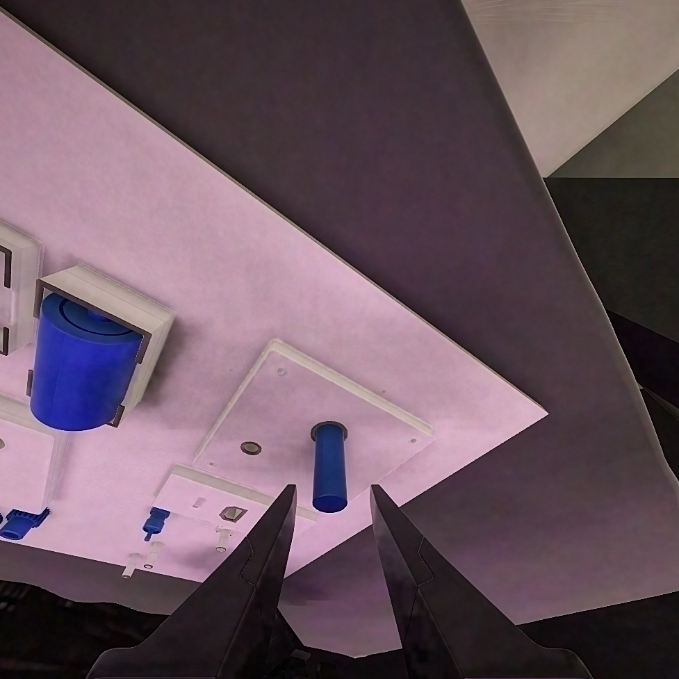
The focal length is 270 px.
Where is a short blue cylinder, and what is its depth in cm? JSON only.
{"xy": [334, 493], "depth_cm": 12.0}
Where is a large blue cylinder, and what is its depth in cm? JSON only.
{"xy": [76, 336], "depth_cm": 9.4}
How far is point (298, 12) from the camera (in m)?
0.079
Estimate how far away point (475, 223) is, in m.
0.112
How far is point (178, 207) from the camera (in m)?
0.100
